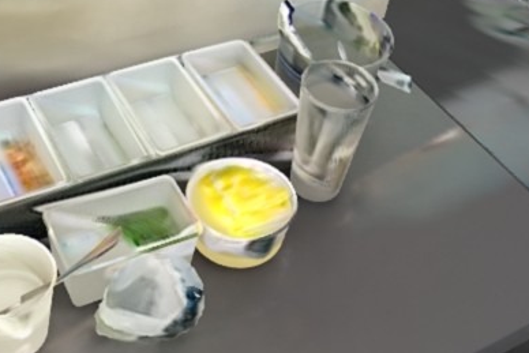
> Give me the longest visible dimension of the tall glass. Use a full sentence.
Tip to tip, the tall glass measures about 0.159 metres.
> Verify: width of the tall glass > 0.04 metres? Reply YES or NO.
YES
